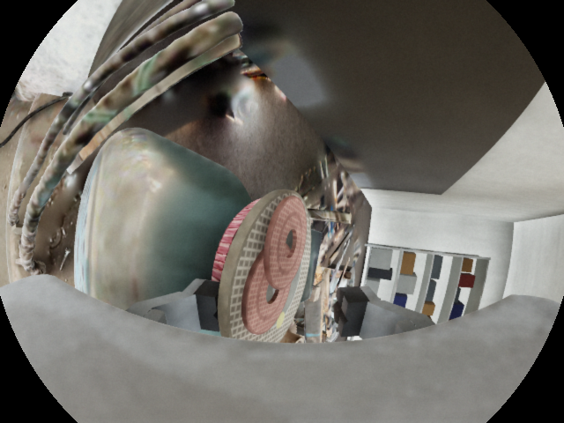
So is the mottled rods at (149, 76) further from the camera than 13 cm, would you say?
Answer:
no
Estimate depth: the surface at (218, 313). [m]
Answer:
It's about 0.070 m away.
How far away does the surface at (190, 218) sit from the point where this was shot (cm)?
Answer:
About 10.6 cm.
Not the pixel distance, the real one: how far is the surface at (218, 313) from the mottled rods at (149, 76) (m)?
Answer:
I'd say 0.107 m.
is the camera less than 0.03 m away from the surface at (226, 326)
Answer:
no
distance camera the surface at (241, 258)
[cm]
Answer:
The surface at (241, 258) sits about 7.5 cm away.
